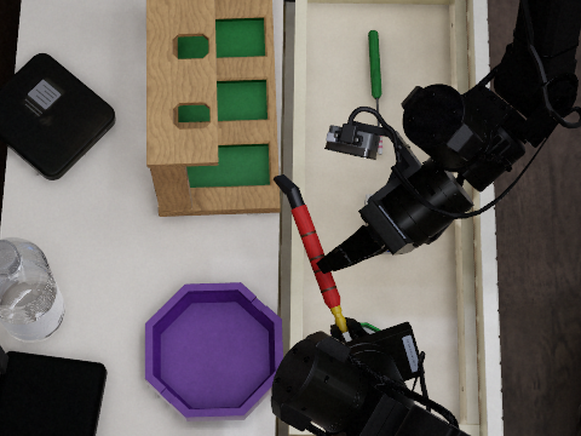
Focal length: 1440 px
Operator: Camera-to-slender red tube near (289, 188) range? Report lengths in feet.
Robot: 4.4
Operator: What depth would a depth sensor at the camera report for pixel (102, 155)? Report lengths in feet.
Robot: 5.1
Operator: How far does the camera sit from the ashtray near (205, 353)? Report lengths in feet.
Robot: 4.8
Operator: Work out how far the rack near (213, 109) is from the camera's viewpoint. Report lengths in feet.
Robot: 4.6
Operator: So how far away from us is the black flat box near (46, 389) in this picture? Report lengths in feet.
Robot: 4.7
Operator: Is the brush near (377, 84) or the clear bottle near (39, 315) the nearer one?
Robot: clear bottle
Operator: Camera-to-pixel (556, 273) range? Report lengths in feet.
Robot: 6.4
